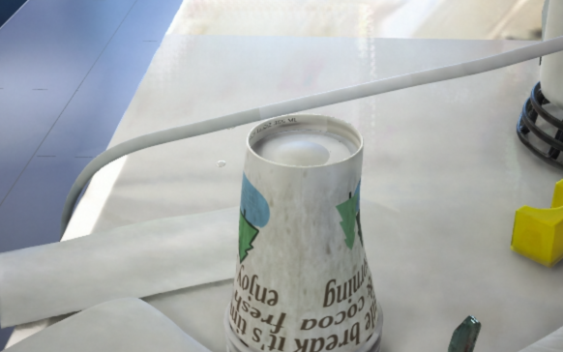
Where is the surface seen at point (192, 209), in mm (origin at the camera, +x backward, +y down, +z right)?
(-647, 24, -65)

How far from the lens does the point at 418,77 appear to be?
0.639 metres

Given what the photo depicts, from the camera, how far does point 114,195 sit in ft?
2.181

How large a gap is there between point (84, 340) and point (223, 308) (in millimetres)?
102

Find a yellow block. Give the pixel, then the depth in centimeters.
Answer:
[552, 233], 56.6 centimeters

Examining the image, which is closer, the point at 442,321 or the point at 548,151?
the point at 442,321

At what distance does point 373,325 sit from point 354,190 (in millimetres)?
88

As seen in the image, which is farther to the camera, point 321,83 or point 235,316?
point 321,83

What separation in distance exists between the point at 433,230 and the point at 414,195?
0.158ft

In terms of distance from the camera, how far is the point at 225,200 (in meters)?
0.657

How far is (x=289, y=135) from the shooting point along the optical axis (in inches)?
18.44

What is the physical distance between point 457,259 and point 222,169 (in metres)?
0.207

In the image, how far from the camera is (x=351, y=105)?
31.42 inches

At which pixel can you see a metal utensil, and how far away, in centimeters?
[463,332], 37.7 centimeters

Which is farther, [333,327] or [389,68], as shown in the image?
[389,68]

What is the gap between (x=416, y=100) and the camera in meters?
0.808

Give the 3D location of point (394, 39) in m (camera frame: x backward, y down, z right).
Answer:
(-0.942, -0.146, 0.120)

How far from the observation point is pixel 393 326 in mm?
529

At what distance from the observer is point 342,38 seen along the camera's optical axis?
94.6cm
